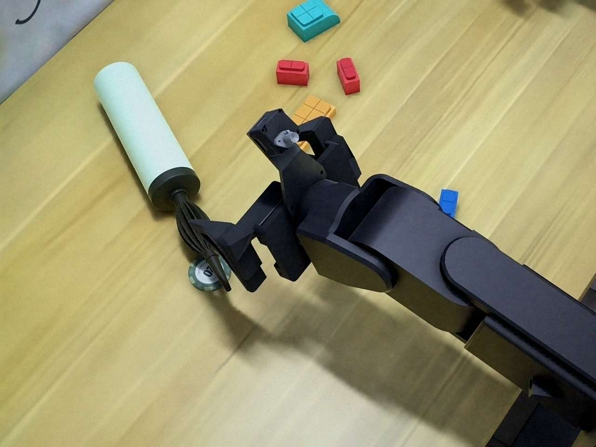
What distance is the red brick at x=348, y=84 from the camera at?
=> 97 centimeters.
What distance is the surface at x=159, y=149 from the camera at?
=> 90 centimeters.
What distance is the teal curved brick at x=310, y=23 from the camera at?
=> 101 centimeters.
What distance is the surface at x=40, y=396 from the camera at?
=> 83 centimeters.
